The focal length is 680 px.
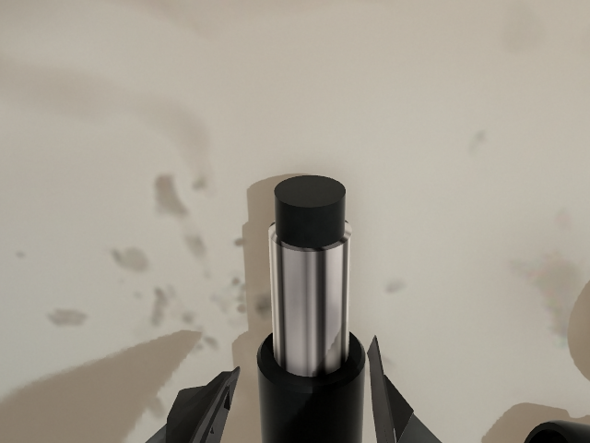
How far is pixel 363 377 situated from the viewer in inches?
5.35

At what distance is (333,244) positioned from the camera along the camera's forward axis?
119 millimetres

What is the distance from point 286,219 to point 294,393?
3.5 centimetres

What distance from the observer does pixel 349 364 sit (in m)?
0.133

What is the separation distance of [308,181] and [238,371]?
1.44 inches

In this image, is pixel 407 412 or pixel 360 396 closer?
pixel 407 412

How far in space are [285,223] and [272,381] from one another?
0.033 meters

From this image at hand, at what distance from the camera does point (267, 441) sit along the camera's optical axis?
14.1 cm

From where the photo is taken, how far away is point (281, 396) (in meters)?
0.131

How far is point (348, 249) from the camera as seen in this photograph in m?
0.122

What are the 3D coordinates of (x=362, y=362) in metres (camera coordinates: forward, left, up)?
(0.135, -0.013, -0.028)

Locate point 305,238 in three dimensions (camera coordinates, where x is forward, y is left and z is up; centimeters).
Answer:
(11.7, -0.2, -0.3)

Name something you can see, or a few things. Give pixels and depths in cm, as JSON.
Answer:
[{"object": "black silver silencer", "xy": [317, 380], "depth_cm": 12.9}]

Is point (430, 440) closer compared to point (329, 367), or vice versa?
point (430, 440)

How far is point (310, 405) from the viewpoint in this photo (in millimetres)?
129

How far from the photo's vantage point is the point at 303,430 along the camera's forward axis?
133mm
